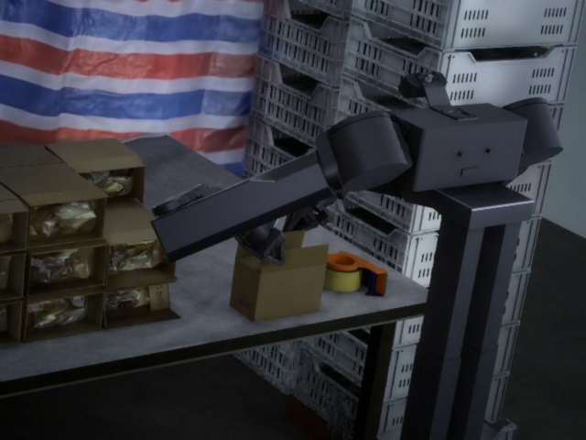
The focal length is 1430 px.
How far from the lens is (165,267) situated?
302.7 cm

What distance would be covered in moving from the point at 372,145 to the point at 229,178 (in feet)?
4.941

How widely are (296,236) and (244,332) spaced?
27.4 centimetres

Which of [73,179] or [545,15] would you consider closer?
[73,179]

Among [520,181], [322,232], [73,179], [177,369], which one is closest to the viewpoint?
[73,179]

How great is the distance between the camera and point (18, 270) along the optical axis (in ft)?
9.143

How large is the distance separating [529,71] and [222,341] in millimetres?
1280

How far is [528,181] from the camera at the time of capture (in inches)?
154.32

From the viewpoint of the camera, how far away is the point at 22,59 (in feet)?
12.712

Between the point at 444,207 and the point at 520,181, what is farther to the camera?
the point at 520,181

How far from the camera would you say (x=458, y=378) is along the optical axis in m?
2.725

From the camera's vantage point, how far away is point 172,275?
3001 millimetres

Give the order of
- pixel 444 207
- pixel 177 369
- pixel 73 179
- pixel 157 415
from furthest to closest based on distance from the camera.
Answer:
pixel 177 369, pixel 157 415, pixel 73 179, pixel 444 207

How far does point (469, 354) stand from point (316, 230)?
3.318 ft

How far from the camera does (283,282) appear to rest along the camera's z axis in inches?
120.72

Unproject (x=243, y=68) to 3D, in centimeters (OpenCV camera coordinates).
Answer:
(-15.4, -46.7, 442.5)

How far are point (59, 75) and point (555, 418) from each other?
6.124 feet

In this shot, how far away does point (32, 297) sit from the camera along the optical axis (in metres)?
2.822

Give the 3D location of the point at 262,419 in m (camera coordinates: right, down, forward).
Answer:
(-0.090, 0.586, 4.224)

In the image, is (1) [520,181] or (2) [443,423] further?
(1) [520,181]

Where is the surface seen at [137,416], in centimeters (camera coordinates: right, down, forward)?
(-44.8, 56.7, 414.1)

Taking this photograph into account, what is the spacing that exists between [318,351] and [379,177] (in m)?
1.639

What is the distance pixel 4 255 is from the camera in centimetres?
273.2
